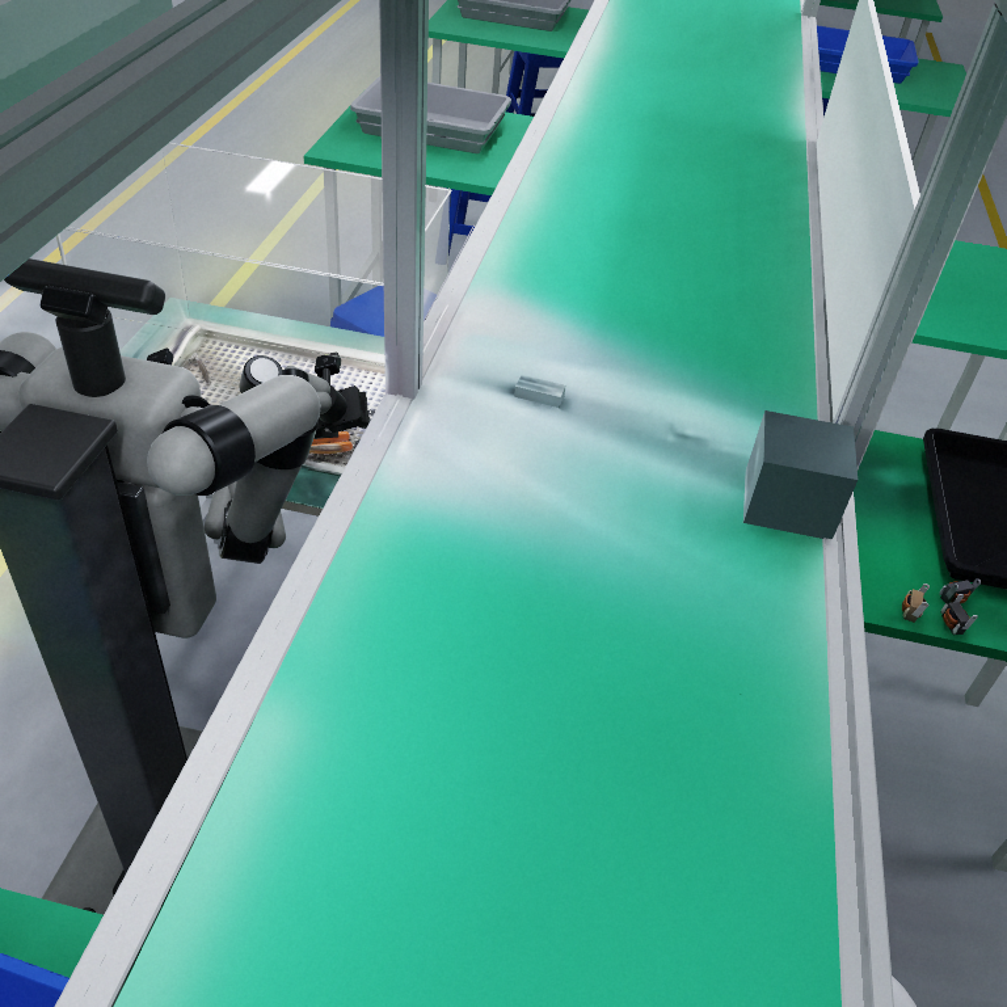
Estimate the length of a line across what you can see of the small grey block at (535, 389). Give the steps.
Physical size ≈ 6.5 cm
Opposite edges: (515, 385), (563, 396)
Size in pixels = √((563 - 515)² + (396 - 385)²) = 49 px
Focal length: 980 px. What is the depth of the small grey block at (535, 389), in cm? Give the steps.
Distance = focal length × physical size / size in pixels = 980 × 6.5 / 49 = 130.0 cm
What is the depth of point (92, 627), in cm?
118.6
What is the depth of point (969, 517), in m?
1.890
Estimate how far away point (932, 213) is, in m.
0.974
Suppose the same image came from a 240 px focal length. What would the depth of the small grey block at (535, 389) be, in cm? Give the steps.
Distance = focal length × physical size / size in pixels = 240 × 6.5 / 49 = 31.8 cm
